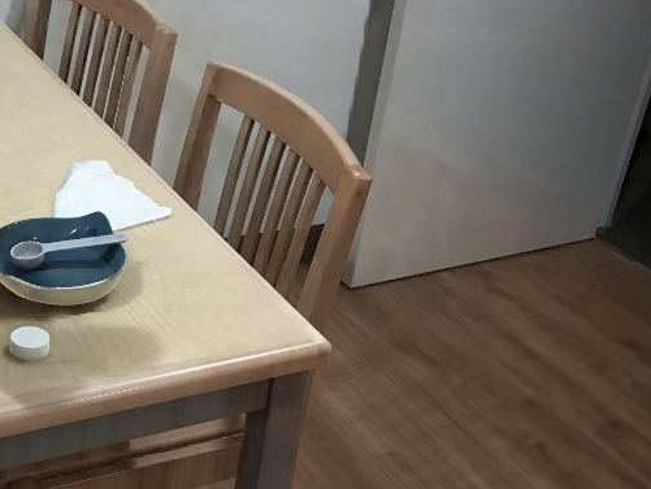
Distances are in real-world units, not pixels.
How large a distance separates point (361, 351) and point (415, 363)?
0.433 feet

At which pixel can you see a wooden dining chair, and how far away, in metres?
(274, 105), 1.810 metres

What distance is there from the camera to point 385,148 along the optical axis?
2897 mm

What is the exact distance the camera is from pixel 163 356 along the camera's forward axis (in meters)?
1.299

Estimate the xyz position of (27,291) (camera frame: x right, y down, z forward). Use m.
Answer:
(-0.351, 0.056, 1.318)

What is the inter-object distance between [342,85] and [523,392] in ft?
2.956

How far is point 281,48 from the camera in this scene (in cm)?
282.2

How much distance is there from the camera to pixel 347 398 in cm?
263.7

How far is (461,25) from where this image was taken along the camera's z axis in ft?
9.343

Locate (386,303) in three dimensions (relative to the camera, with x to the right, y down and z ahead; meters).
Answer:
(0.161, 0.157, 3.053)

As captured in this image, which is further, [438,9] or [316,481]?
[438,9]

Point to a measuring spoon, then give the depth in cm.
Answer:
(24,252), 142.5 cm

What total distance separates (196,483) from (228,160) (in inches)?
51.61

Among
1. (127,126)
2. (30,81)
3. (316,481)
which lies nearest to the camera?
(30,81)

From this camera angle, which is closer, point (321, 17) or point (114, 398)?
point (114, 398)

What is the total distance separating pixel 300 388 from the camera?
4.679ft

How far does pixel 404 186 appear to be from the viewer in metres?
3.004

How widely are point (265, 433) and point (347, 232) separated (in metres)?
0.337

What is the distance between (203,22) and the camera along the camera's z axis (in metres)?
2.665
